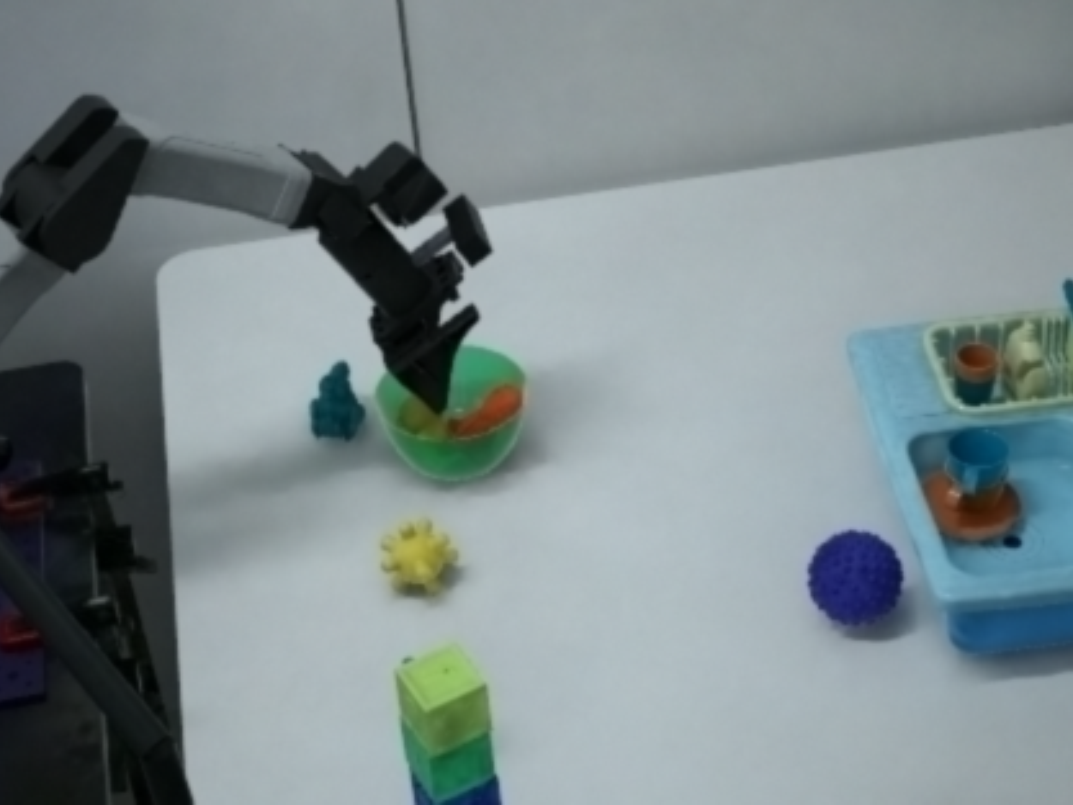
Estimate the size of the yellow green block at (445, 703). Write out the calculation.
Physical size ~ 7.4 cm
Opposite edges: (423, 655), (464, 742)
Size in pixels = sqrt((464 - 423)**2 + (742 - 655)**2) = 96 px
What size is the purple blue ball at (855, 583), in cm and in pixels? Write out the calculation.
Physical size ~ 8.4 cm
Opposite edges: (855, 530), (855, 624)
Size in pixels = 624 - 530 = 94 px
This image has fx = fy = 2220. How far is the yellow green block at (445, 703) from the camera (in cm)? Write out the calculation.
Depth = focal length * physical size / size in pixels = 2220 * 7.4 / 96 = 171.1 cm
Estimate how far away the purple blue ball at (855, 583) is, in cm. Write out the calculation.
Depth = focal length * physical size / size in pixels = 2220 * 8.4 / 94 = 198.4 cm
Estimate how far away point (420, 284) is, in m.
2.098
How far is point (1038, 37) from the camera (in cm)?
260.0
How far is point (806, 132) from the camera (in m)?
2.620
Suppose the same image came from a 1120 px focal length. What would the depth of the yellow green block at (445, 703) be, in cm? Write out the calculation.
Depth = focal length * physical size / size in pixels = 1120 * 7.4 / 96 = 86.3 cm
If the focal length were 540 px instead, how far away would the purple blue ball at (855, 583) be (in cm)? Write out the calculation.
Depth = focal length * physical size / size in pixels = 540 * 8.4 / 94 = 48.3 cm
